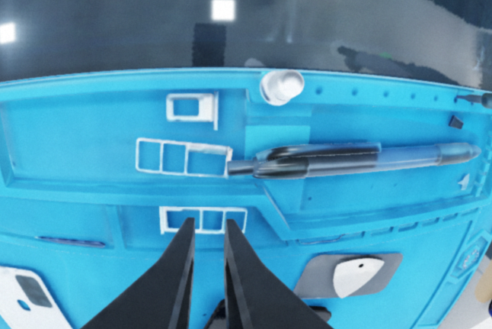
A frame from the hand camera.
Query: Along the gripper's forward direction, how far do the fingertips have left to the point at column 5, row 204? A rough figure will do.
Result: about 1 cm
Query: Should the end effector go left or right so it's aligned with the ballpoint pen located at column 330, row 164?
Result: right
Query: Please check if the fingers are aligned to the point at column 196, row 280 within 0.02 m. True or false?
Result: false
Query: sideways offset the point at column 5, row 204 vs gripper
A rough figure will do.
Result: 11 cm left
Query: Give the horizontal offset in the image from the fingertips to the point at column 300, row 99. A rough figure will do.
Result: 3 cm right
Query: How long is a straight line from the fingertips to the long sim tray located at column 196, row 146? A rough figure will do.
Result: about 3 cm
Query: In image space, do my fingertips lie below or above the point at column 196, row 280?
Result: above
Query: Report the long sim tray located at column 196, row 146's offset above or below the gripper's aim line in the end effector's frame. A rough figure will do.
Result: 3 cm up
